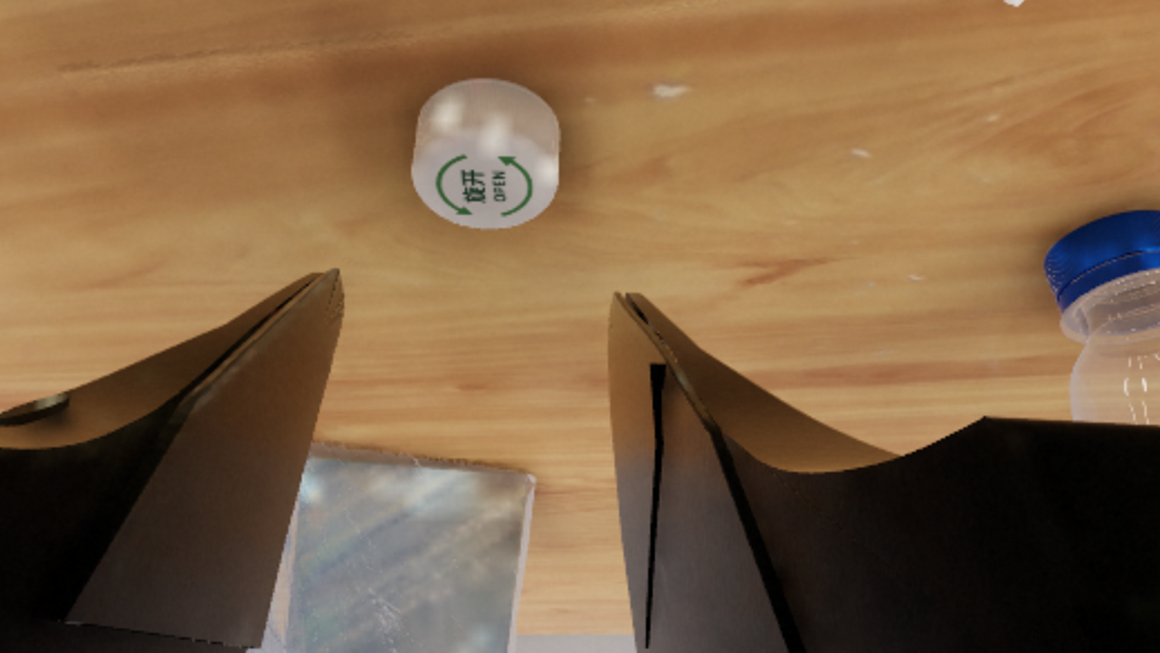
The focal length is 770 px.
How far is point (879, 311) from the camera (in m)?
0.218
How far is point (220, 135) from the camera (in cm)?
16.7
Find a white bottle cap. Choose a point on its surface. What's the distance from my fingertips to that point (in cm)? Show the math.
Where the fingertips would meet: at (476, 274), depth ≈ 14.2 cm
White bottle cap: at (497, 130), depth ≈ 14.4 cm
Ahead = object depth - fingertip depth = 14.4 - 14.2 = 0.2 cm
Right of the fingertips ≈ 0.4 cm
Down from the fingertips ≈ -2.7 cm
Distance = sqrt(ahead^2 + right^2 + down^2) = sqrt(0.2^2 + 0.4^2 + (-2.7)^2) = 2.7 cm
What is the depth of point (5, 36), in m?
0.147
